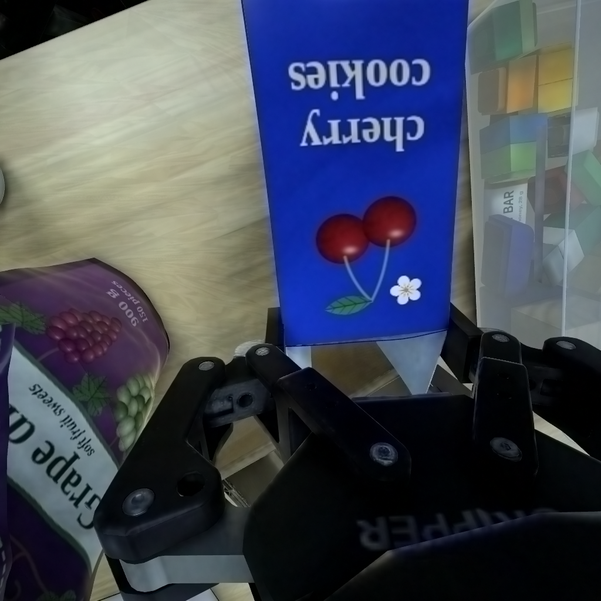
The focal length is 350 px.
From where this photo was taken, how far away is point (559, 461)?
=> 75 millimetres.
Which is nearer to us in this shot, point (78, 309) or point (321, 100)?
=> Point (321, 100).
What's the z-distance of point (85, 181) from the camera?
=> 268 millimetres.
Would you say point (448, 434) lies more than 100 millimetres from where the camera is?
=> No.
From this vantage point, how far off is point (402, 304)?
=> 138 millimetres.
What's the depth to point (3, 225)?
=> 271 millimetres.
Point (3, 225) and point (85, 181): distance?
=> 74 millimetres.
